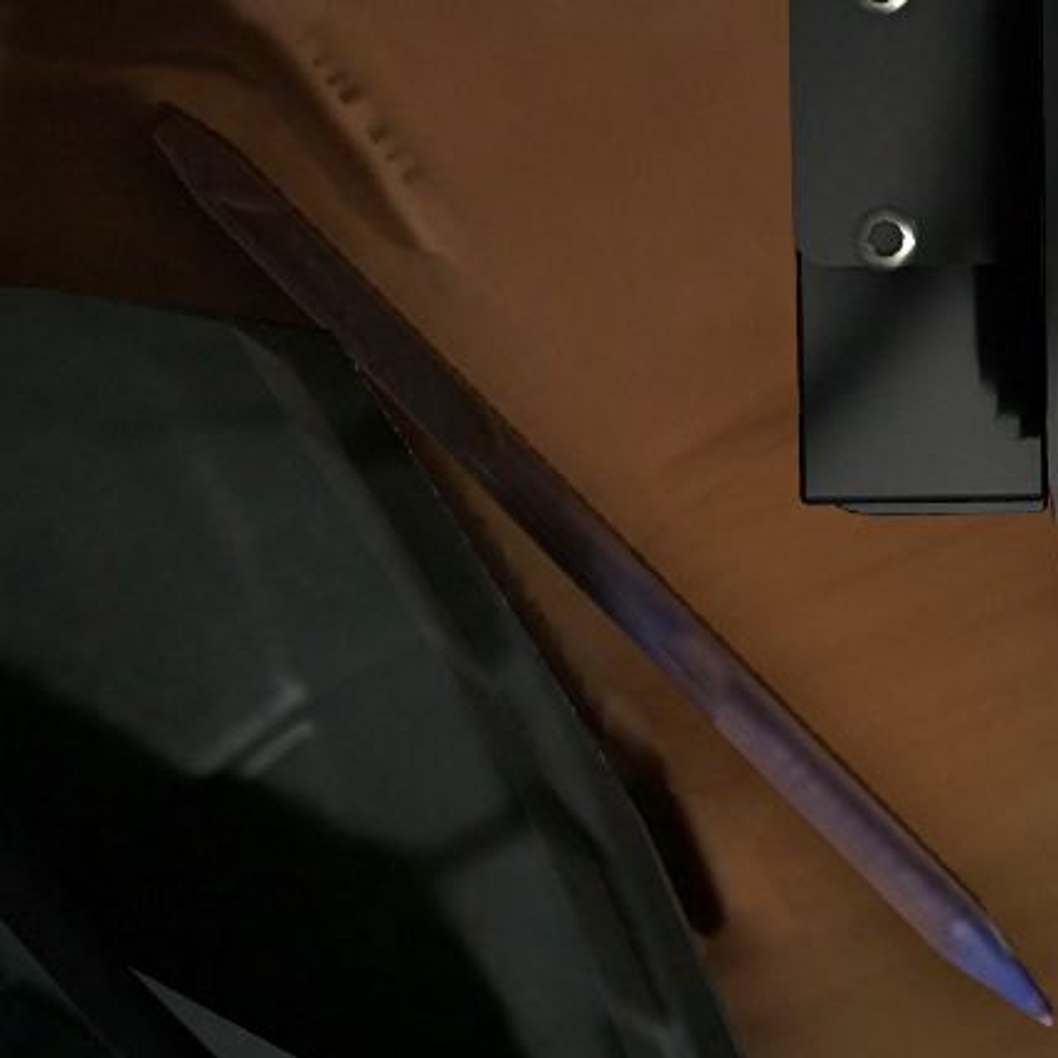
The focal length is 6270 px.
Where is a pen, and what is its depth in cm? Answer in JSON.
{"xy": [287, 250], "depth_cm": 73.2}
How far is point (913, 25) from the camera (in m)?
0.500
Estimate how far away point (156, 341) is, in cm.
66.6
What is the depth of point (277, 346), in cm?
69.4
